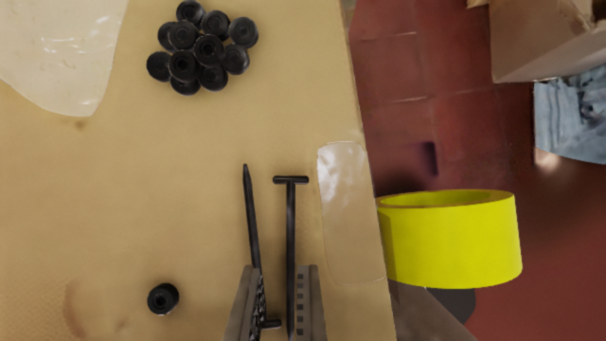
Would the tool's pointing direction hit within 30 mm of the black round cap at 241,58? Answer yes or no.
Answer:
no
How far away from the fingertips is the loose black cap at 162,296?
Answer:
~85 mm
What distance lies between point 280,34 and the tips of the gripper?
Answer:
~129 mm
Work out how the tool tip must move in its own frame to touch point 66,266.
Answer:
left by 124 mm / down by 33 mm / forward by 40 mm
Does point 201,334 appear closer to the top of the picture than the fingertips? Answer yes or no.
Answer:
no
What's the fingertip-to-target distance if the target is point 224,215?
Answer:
~63 mm
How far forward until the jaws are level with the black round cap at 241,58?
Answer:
~88 mm
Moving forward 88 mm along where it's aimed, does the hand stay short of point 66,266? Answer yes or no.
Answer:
no
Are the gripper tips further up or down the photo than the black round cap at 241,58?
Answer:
down
